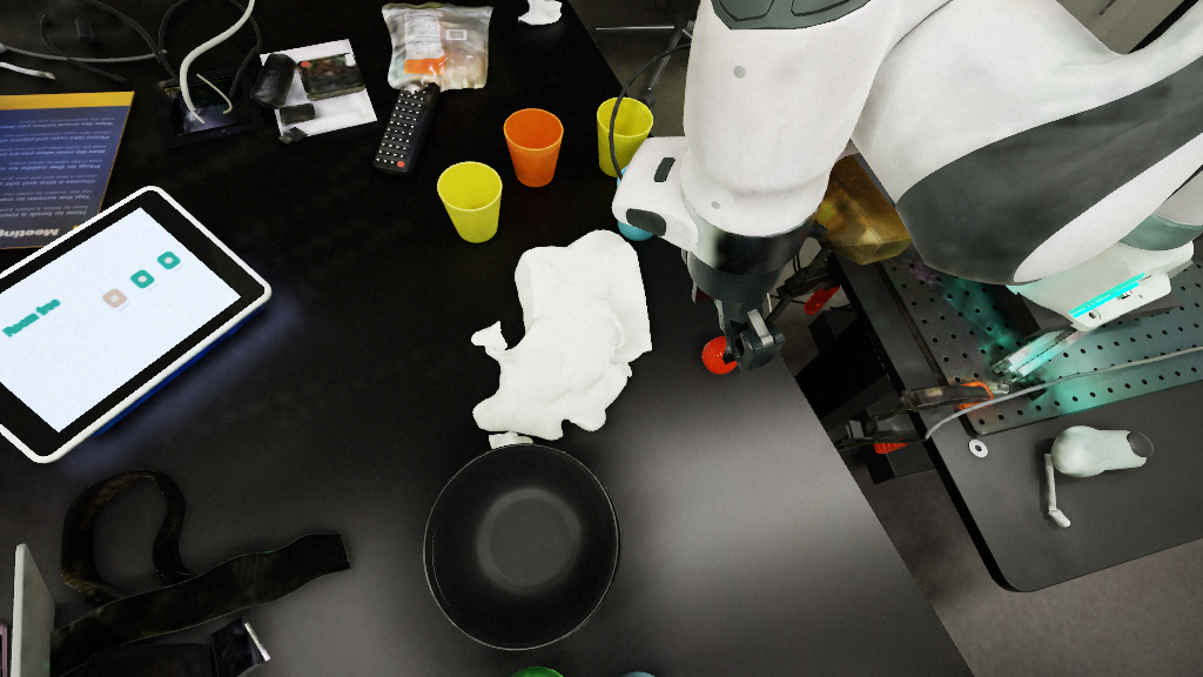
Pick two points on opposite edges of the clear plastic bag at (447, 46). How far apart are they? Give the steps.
Real size ≈ 14.9 cm
Edge pixels: (392, 45), (487, 48)
Size in the image = √((487 - 392)² + (48 - 45)²) = 95 px
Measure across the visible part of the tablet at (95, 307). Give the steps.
Real size ≈ 19.2 cm
Edge pixels: (48, 244), (158, 390)
Size in the image = √((158 - 48)² + (390 - 244)²) = 183 px
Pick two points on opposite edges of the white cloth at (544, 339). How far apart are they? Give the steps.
Real size ≈ 20.8 cm
Edge pixels: (485, 348), (649, 324)
Size in the image = √((649 - 485)² + (348 - 324)²) = 166 px
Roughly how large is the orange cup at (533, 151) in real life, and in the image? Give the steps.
Real size ≈ 10.5 cm
Edge pixels: (533, 108), (533, 186)
Size in the image = 186 - 108 = 78 px
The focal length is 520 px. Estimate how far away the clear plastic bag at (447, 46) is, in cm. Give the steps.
Distance from the camera = focal length · real size / size in the image = 520 · 14.9 / 95 = 81.6 cm
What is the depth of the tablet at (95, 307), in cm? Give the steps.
Distance from the camera = focal length · real size / size in the image = 520 · 19.2 / 183 = 54.6 cm
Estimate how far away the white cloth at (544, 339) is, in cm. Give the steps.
Distance from the camera = focal length · real size / size in the image = 520 · 20.8 / 166 = 65.2 cm
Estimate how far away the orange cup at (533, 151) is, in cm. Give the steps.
Distance from the camera = focal length · real size / size in the image = 520 · 10.5 / 78 = 70.0 cm
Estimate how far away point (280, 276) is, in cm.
66.5
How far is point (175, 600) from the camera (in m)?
0.480
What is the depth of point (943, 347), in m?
0.613
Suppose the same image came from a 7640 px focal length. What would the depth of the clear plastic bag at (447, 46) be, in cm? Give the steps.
Distance from the camera = focal length · real size / size in the image = 7640 · 14.9 / 95 = 1198.3 cm
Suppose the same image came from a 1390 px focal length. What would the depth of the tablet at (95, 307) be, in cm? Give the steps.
Distance from the camera = focal length · real size / size in the image = 1390 · 19.2 / 183 = 145.8 cm
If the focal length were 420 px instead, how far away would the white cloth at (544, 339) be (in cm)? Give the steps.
Distance from the camera = focal length · real size / size in the image = 420 · 20.8 / 166 = 52.6 cm
